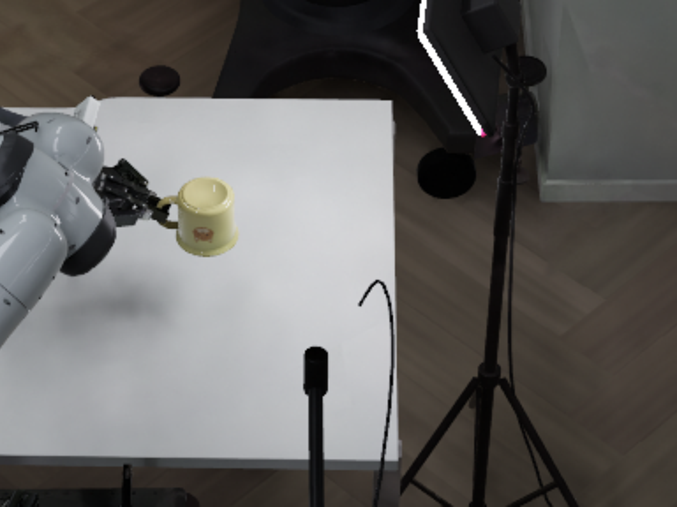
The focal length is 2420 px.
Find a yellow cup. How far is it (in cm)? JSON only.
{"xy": [201, 201], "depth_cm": 361.6}
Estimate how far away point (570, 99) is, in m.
4.751
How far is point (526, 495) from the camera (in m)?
4.192
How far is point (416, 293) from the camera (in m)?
4.757
